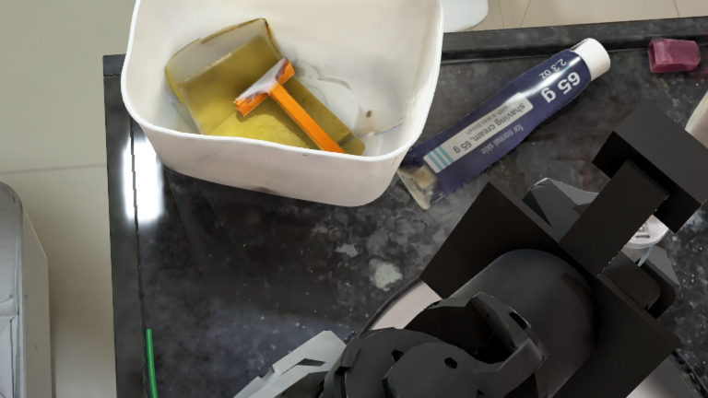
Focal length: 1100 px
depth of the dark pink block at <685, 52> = 77 cm.
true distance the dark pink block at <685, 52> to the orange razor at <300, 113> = 28 cm.
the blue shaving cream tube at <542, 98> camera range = 75 cm.
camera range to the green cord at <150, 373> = 65 cm.
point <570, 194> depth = 49 cm.
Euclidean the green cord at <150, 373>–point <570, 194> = 29 cm.
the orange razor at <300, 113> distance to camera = 71 cm.
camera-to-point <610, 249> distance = 43 cm.
